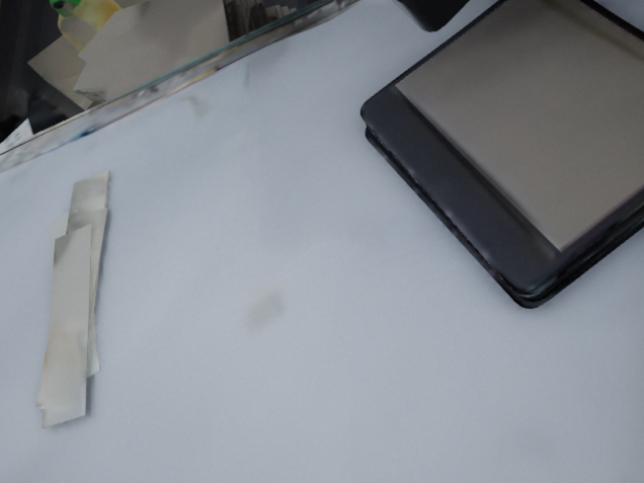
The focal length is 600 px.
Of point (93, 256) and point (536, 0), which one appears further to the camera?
point (93, 256)

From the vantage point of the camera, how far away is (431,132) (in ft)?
1.34

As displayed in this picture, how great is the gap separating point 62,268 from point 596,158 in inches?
17.13

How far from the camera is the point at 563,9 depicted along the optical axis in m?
0.40

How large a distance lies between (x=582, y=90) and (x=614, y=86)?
1.7 cm

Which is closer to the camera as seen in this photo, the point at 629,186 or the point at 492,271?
the point at 629,186

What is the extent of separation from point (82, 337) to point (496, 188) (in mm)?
342

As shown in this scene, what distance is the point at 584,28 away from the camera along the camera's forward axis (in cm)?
38.6

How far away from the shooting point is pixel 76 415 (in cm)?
45.9

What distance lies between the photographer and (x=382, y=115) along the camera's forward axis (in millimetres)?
429

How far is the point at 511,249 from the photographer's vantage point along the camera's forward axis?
13.55 inches

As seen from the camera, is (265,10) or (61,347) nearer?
(61,347)

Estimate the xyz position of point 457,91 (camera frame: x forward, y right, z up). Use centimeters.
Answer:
(40.9, 9.2, 10.1)

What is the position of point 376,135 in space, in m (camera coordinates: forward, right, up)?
(0.433, 0.039, 0.076)

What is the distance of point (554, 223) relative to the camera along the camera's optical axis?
0.34 meters

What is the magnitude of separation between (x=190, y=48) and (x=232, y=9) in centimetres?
6.3

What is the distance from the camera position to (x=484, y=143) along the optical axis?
383 millimetres

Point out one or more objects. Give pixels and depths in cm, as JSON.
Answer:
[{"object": "cream strip", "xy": [77, 259], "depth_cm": 52.9}]
